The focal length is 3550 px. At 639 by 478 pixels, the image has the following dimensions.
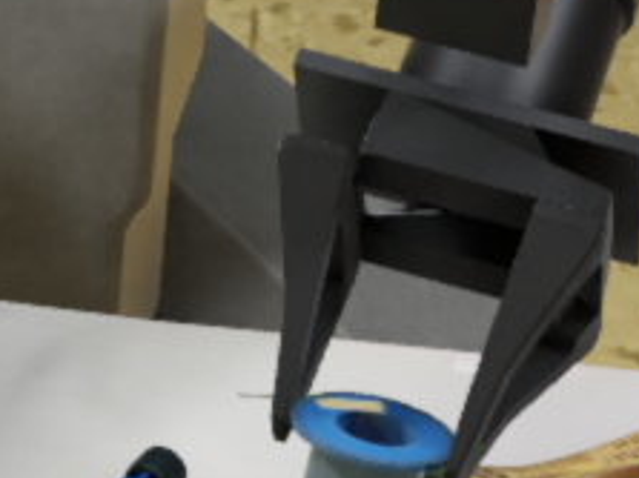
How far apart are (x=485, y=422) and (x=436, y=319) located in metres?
0.800

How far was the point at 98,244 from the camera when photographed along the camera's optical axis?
146.7 centimetres

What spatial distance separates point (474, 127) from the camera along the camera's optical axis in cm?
97.7

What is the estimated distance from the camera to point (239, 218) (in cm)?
169.3

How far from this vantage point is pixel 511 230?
1010 millimetres

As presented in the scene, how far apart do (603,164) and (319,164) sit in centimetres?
7.9

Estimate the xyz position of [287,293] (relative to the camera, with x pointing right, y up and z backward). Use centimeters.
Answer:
(-0.9, -1.5, -96.5)

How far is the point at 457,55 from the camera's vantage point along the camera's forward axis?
99.2 cm

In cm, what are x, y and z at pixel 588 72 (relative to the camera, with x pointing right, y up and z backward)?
(7.6, 4.7, -100.4)

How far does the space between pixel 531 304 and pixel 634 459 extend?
250mm

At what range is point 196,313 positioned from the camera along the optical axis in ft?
5.541

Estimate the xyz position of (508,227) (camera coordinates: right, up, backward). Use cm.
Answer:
(5.4, 0.3, -101.0)

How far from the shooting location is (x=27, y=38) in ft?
4.688

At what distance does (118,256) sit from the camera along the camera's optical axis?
147.4cm

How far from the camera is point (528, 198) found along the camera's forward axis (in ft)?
3.165
